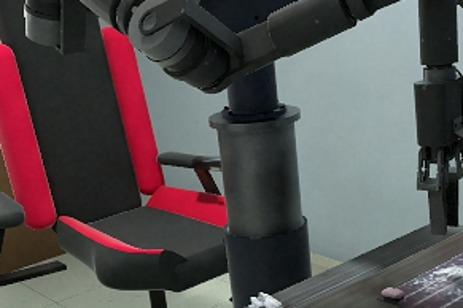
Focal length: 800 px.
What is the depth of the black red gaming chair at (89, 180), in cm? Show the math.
Actual size ≈ 63.3 cm
Edge pixels: (9, 182), (211, 177)
Size in pixels = √((211 - 9)² + (182 - 177)²) = 202 px
Depth = focal length × actual size / size in pixels = 800 × 63.3 / 202 = 250.7 cm
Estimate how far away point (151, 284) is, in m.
2.185
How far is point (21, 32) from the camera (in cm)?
247.4
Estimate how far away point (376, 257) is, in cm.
148.9
